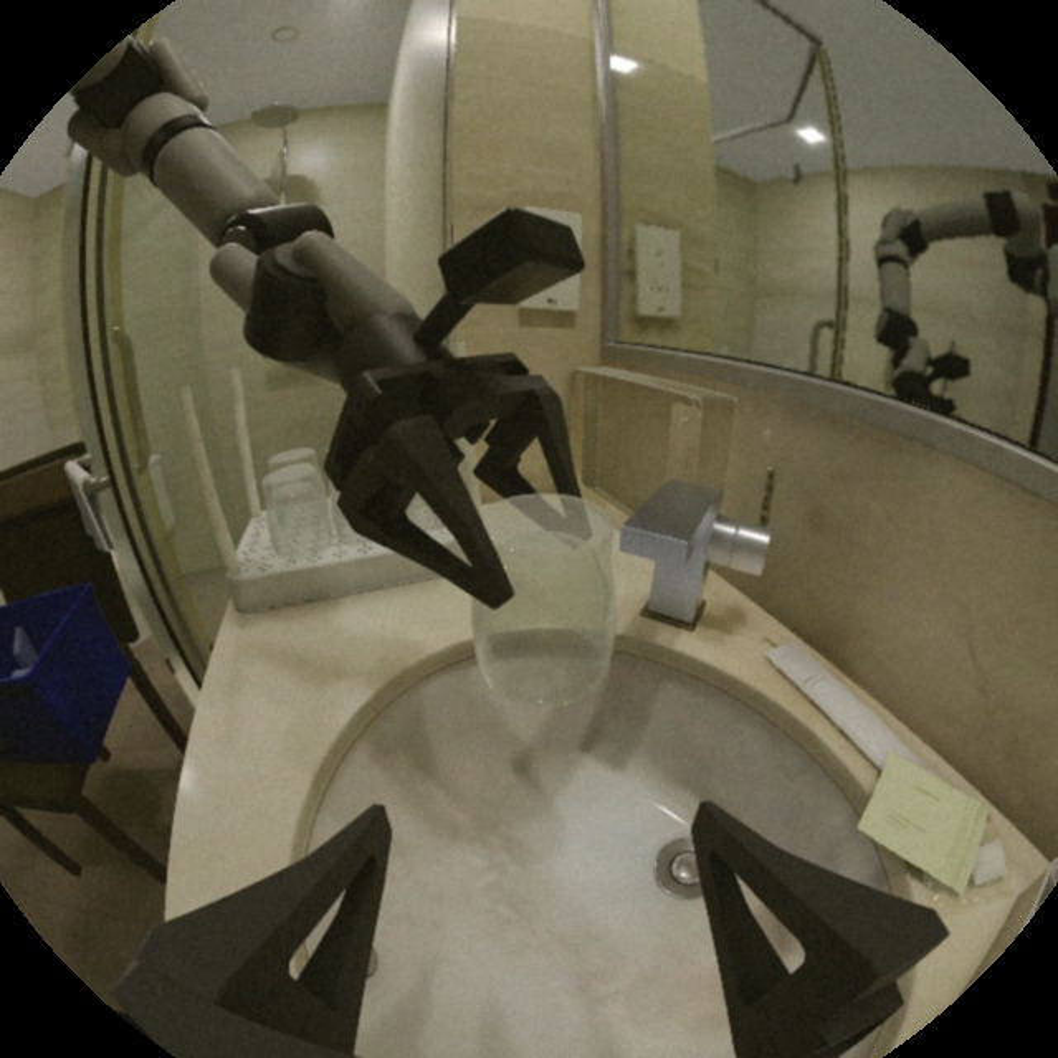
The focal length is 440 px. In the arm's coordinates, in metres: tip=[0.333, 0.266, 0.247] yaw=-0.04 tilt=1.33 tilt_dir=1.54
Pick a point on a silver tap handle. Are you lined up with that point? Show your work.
Silver tap handle: at (731, 549)
Where the gripper would land if it went straight down: (537, 954)
Gap right in the picture: about 0.157 m
Gap up in the picture: about 0.229 m
Picture right, in the arm's axes = (cos(yaw), sin(yaw)) = (cos(-0.04), sin(-0.04)) = (0.999, -0.040)
Picture up, in the arm's axes = (-sin(yaw), cos(yaw)) = (0.040, 0.999)
Move = gap right * picture right + gap up * picture up = 0.157 * (0.999, -0.040) + 0.229 * (0.040, 0.999) = (0.166, 0.222) m
Goal = tip + move = (0.333, 0.266) + (0.166, 0.222) = (0.499, 0.488) m
Distance to move = sqrt(0.166^2 + 0.222^2) = 0.277 m
Lined up (within 0.02 m)? 0.277 >= 0.02, so no
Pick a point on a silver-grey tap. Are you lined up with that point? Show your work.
Silver-grey tap: at (670, 513)
Where the gripper would land if it went straight down: (537, 954)
Gap right in the picture: about 0.090 m
Gap up in the picture: about 0.203 m
Picture right, in the arm's axes = (cos(yaw), sin(yaw)) = (cos(-0.04), sin(-0.04)) = (0.999, -0.040)
Picture up, in the arm's axes = (-sin(yaw), cos(yaw)) = (0.040, 0.999)
Move = gap right * picture right + gap up * picture up = 0.090 * (0.999, -0.040) + 0.203 * (0.040, 0.999) = (0.098, 0.199) m
Goal = tip + move = (0.333, 0.266) + (0.098, 0.199) = (0.431, 0.465) m
Distance to move = sqrt(0.098^2 + 0.199^2) = 0.222 m
Lined up (within 0.02 m)? 0.222 >= 0.02, so no
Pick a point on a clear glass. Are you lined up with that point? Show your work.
Clear glass: at (574, 549)
Where the gripper would land if it went straight down: (537, 954)
Gap right in the picture: about 0.013 m
Gap up in the picture: about 0.089 m
Picture right, in the arm's axes = (cos(yaw), sin(yaw)) = (cos(-0.04), sin(-0.04)) = (0.999, -0.040)
Picture up, in the arm's axes = (-sin(yaw), cos(yaw)) = (0.040, 0.999)
Move = gap right * picture right + gap up * picture up = 0.013 * (0.999, -0.040) + 0.089 * (0.040, 0.999) = (0.017, 0.088) m
Goal = tip + move = (0.333, 0.266) + (0.017, 0.088) = (0.350, 0.354) m
Distance to move = sqrt(0.017^2 + 0.088^2) = 0.090 m
Lined up (within 0.02 m)? 0.090 >= 0.02, so no
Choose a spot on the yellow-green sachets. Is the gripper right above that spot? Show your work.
Yellow-green sachets: at (936, 812)
Where the gripper would land if it went straight down: (537, 954)
Gap right in the picture: about 0.253 m
Gap up in the picture: about -0.001 m
Picture right, in the arm's axes = (cos(yaw), sin(yaw)) = (cos(-0.04), sin(-0.04)) = (0.999, -0.040)
Picture up, in the arm's axes = (-sin(yaw), cos(yaw)) = (0.040, 0.999)
Move = gap right * picture right + gap up * picture up = 0.253 * (0.999, -0.040) + (-0.001) * (0.040, 0.999) = (0.253, -0.011) m
Goal = tip + move = (0.333, 0.266) + (0.253, -0.011) = (0.586, 0.255) m
Distance to move = sqrt(0.253^2 + (-0.011)^2) = 0.253 m
Lined up (within 0.02 m)? 0.253 >= 0.02, so no
